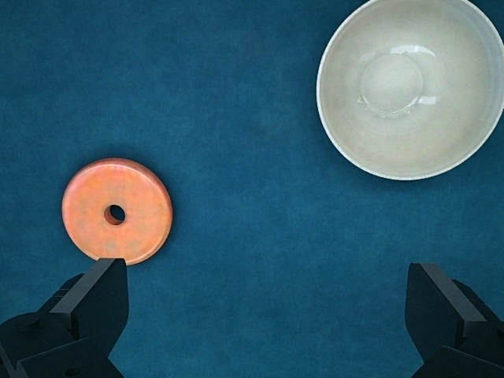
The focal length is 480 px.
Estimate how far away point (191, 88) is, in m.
0.365
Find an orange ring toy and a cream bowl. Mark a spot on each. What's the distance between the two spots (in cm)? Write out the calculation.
Orange ring toy: pixel (150, 200), depth ≈ 37.2 cm
Cream bowl: pixel (378, 94), depth ≈ 35.4 cm
Gap across the image ≈ 19.0 cm
Depth gap = 37.2 − 35.4 = 1.8 cm
Total distance = √(gap across the image² + depth gap²) = √(19.0² + 1.8²) = 19.1 cm
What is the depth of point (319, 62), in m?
0.356
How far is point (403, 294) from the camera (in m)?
0.394
